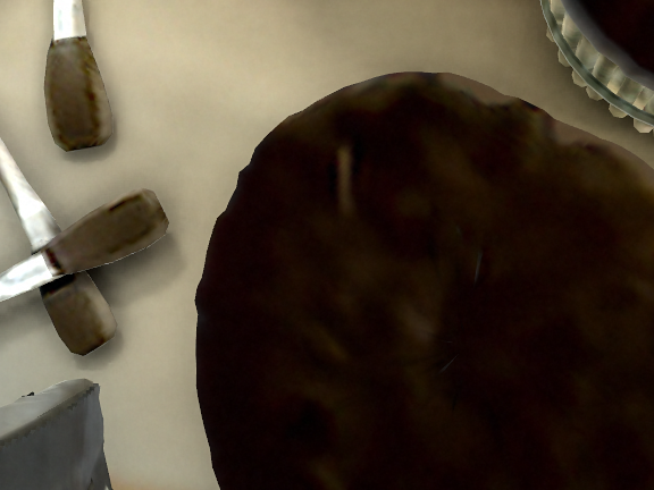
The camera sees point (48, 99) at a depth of 0.168 m.
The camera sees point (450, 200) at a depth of 0.118 m.
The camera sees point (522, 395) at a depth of 0.113 m.
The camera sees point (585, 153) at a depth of 0.120 m.
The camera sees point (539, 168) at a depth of 0.119 m.
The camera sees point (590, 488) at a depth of 0.112 m.
